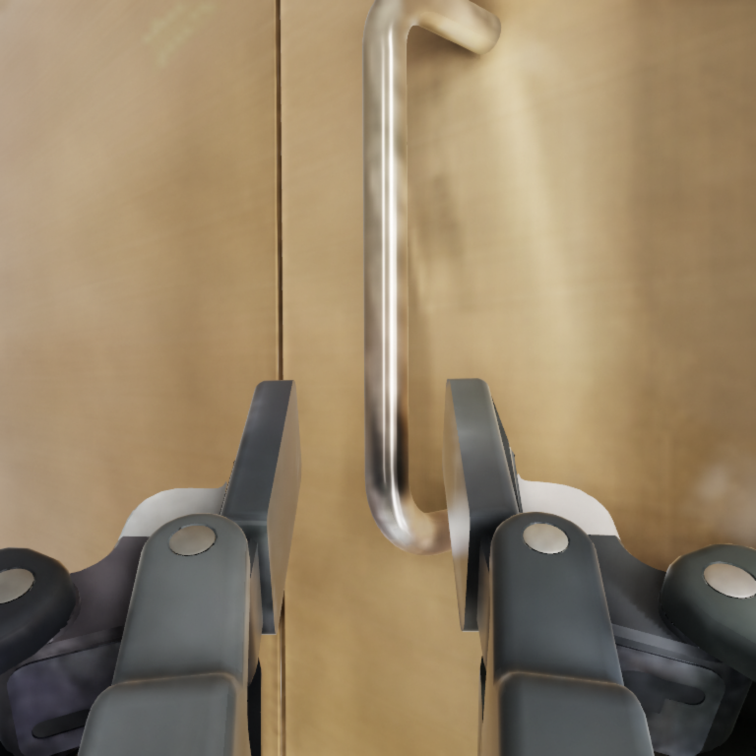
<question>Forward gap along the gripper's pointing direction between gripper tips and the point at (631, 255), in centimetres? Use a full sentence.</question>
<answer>Only counting the approach direction, the point at (631, 255) is forward of the fingertip plane by 1.3 cm.</answer>
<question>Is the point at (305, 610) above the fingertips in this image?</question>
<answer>No.</answer>
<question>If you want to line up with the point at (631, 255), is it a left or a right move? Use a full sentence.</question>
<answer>To reach the point at (631, 255), the hand has to go right.</answer>
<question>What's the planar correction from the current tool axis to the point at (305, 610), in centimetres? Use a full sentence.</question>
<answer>The sideways and vertical offset from the gripper's axis to the point at (305, 610) is 1.9 cm to the left and 8.2 cm down.</answer>
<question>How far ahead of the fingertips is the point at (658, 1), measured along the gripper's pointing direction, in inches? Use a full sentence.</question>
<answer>Ignoring sideways offset, the point at (658, 1) is ahead of the fingertips along the tool axis by 1.2 in.</answer>
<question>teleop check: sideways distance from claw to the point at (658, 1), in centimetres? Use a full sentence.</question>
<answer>The left-right offset of the point at (658, 1) with respect to the end effector is 4.9 cm to the right.</answer>
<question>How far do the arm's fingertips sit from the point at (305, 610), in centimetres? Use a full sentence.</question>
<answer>The Euclidean distance from the gripper fingertips to the point at (305, 610) is 9.0 cm.</answer>
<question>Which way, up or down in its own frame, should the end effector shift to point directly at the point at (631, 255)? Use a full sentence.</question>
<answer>To aim directly at the point at (631, 255), the end effector must shift, in its own frame, up.</answer>
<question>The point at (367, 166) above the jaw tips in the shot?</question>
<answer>Yes.</answer>
